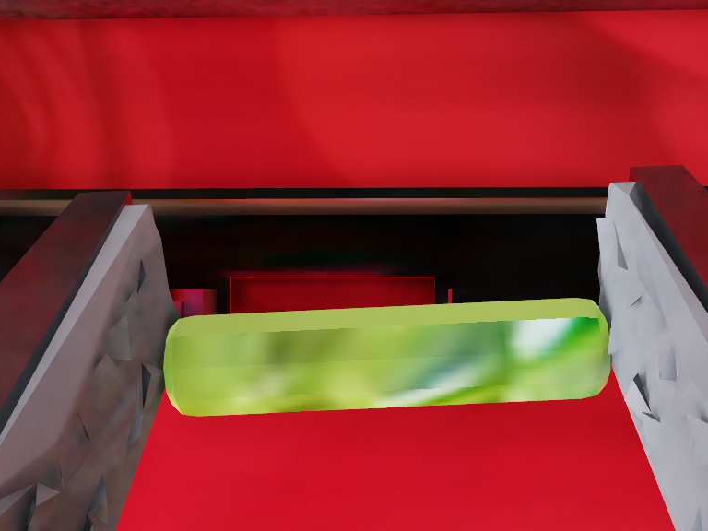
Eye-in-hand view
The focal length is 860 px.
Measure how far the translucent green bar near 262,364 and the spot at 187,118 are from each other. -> Approx. 8.7 cm
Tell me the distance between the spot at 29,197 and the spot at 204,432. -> Approx. 4.9 cm
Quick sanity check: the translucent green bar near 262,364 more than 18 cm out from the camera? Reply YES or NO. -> NO
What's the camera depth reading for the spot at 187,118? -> Approx. 15.0 cm
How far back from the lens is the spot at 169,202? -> Approx. 12.8 cm
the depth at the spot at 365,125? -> Approx. 14.8 cm
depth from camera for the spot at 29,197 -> Approx. 12.5 cm
